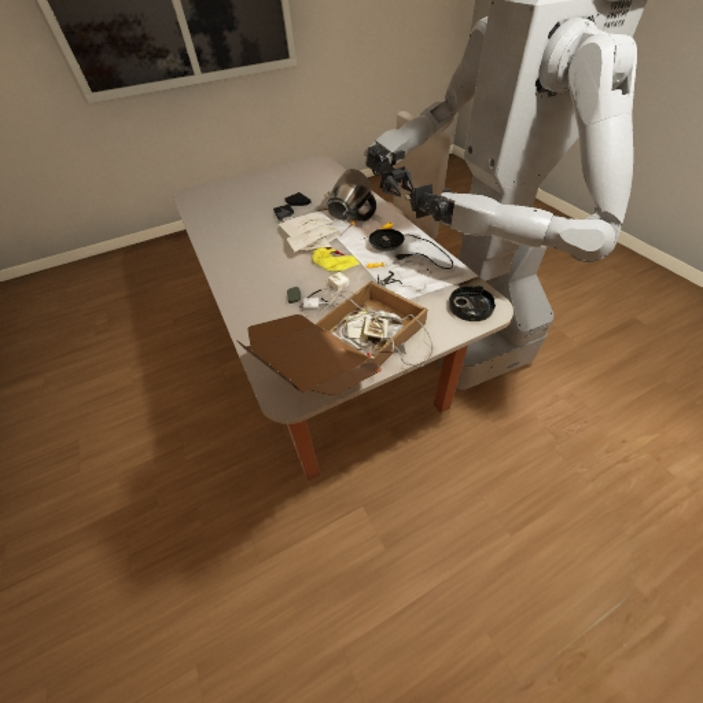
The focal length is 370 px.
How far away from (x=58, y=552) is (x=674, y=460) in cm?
262.8

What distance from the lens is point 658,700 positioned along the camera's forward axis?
44.75 inches

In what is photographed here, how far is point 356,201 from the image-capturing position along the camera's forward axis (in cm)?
161.8

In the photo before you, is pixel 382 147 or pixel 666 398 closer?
pixel 382 147

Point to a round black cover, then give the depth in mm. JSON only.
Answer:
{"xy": [490, 297], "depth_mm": 1266}

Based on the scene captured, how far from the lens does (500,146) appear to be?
3.746 feet

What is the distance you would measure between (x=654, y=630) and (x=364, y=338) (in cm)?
138.8

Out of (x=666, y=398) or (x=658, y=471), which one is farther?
(x=666, y=398)

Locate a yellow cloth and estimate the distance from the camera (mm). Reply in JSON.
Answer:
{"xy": [330, 261], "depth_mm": 1440}

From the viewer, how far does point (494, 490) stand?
1.57 meters

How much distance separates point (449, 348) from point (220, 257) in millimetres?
1005

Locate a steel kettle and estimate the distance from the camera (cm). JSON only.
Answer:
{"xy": [353, 195], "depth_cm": 160.3}

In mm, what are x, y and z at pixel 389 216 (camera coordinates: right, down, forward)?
(172, -615, 1682)

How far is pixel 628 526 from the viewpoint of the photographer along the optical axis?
4.789 feet

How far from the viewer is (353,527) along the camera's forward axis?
150.5 cm

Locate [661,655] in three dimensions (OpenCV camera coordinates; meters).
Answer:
(1.008, 0.990, 1.205)

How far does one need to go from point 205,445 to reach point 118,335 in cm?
106.6

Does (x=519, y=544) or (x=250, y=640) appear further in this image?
(x=519, y=544)

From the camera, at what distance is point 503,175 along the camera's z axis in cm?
121.0

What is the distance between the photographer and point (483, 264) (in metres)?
1.50
